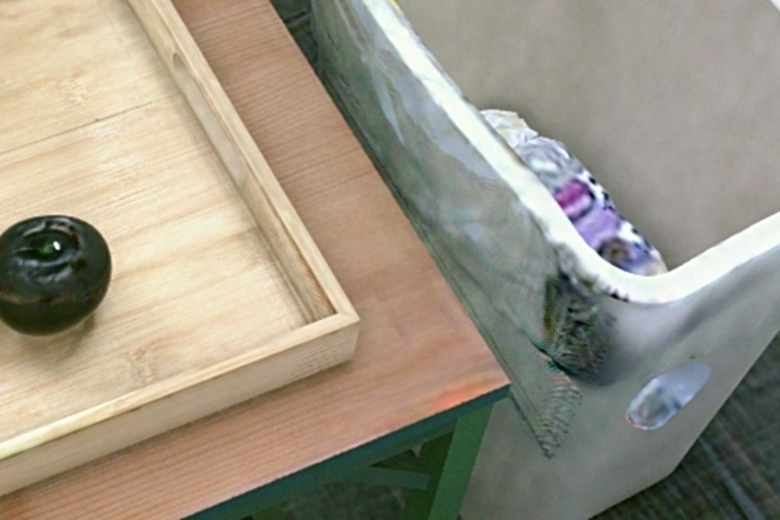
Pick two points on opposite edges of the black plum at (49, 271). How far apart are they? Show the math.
Physical size ≈ 5.7 cm
Edge pixels: (49, 215), (49, 336)
Size in the image = 336 − 215 = 121 px
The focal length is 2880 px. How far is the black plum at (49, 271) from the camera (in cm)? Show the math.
Depth = focal length × physical size / size in the image = 2880 × 5.7 / 121 = 135.7 cm
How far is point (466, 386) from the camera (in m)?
1.387
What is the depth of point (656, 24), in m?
1.767
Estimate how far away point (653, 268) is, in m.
1.819
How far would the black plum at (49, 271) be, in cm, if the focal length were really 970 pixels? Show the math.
Depth = focal length × physical size / size in the image = 970 × 5.7 / 121 = 45.7 cm
